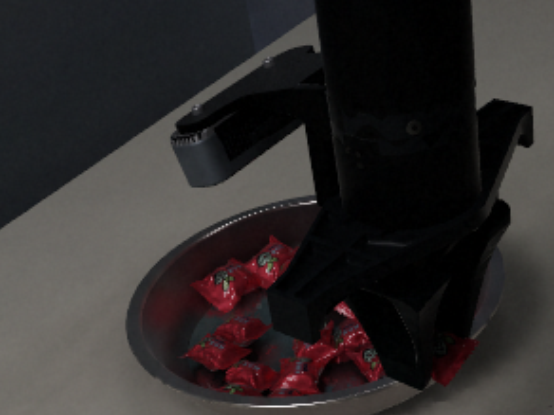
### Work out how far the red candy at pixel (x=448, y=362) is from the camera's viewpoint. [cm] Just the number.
51.4

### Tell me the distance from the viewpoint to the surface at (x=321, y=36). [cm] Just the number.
43.3

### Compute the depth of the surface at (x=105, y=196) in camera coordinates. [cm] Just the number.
95.3

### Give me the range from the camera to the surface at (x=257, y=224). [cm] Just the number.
80.6

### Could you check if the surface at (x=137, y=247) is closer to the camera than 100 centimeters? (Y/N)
Y

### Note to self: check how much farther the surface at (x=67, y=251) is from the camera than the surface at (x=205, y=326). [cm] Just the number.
12.7

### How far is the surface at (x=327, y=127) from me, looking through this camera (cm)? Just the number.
46.3

